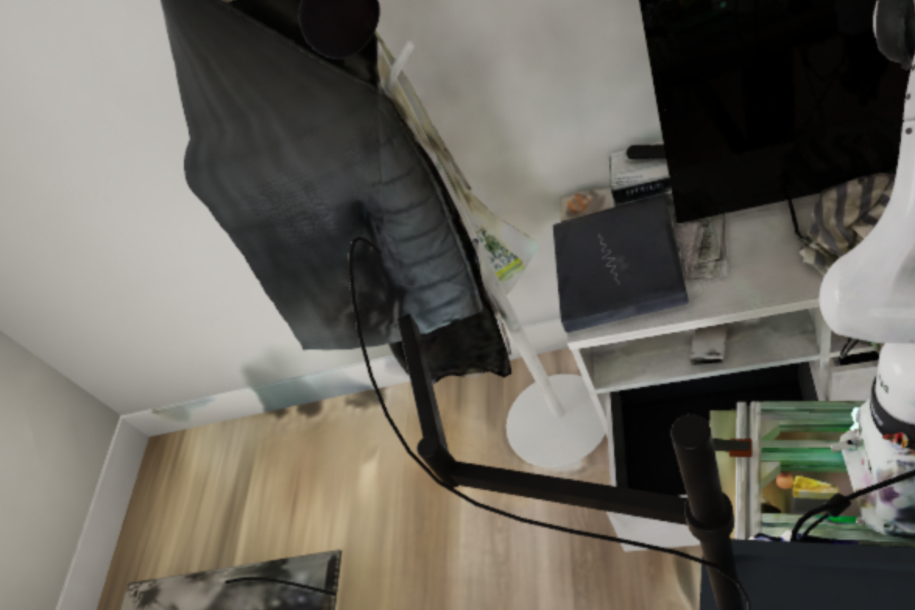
Prompt: In the real world, how wide is the dark blue-grey flat box at <607, 281>, in metres? No need to be exact.
Response: The real-world width of the dark blue-grey flat box at <607, 281> is close to 0.3 m.

Prompt: Quick one: depth of the dark blue-grey flat box at <607, 281>, in metres? No need to be exact.
Response: The dark blue-grey flat box at <607, 281> has a depth from the camera of 1.6 m.

